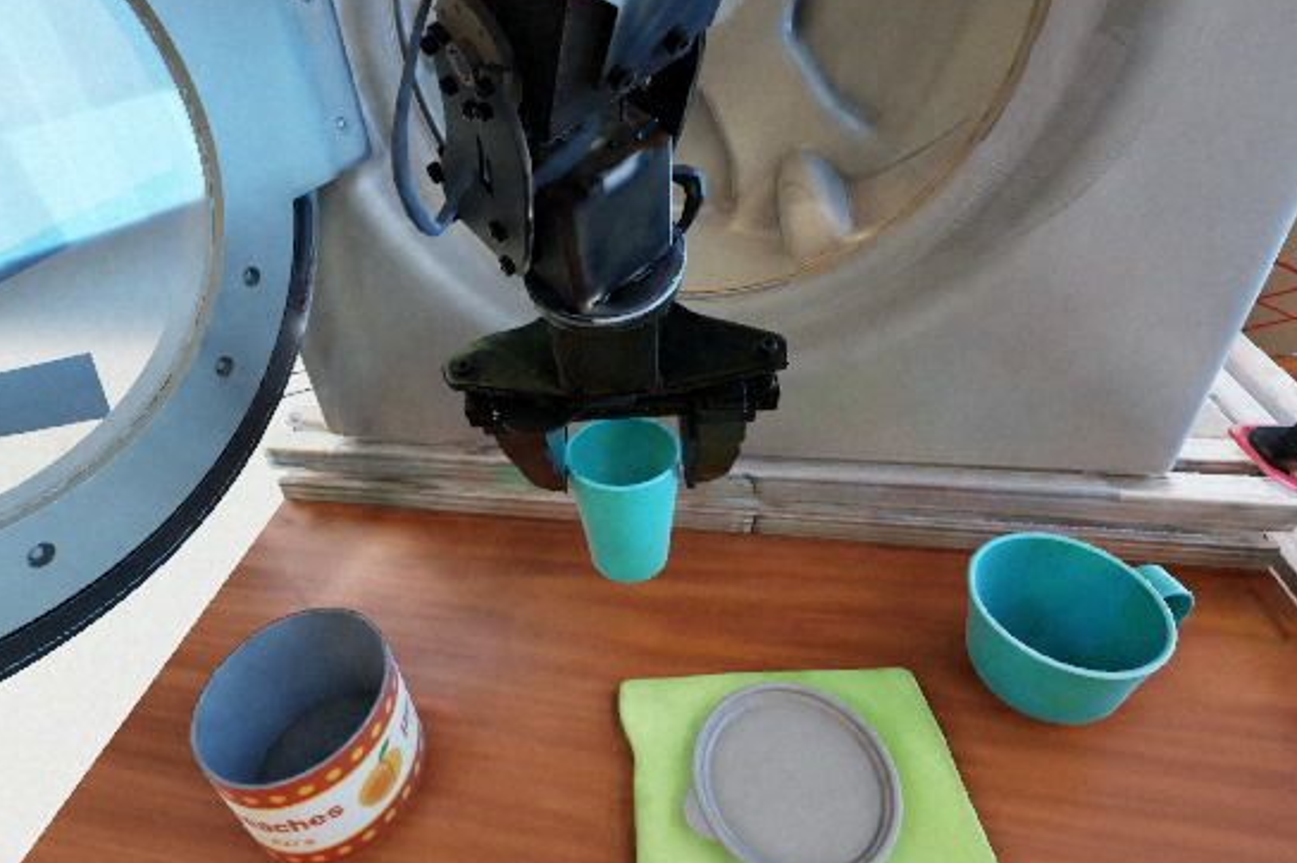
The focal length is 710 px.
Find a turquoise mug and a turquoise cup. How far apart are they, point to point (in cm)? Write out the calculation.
Turquoise mug: at (1038, 630), depth ≈ 27.0 cm
Turquoise cup: at (616, 463), depth ≈ 27.6 cm
Offset in the image plane ≈ 17.3 cm
Depth offset = 27.6 - 27.0 = 0.6 cm
Distance = √(offset in the image plane² + depth offset²) = √(17.3² + 0.6²) = 17.3 cm
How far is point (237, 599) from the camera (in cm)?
33.5
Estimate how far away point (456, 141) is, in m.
0.137
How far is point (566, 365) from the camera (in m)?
0.193
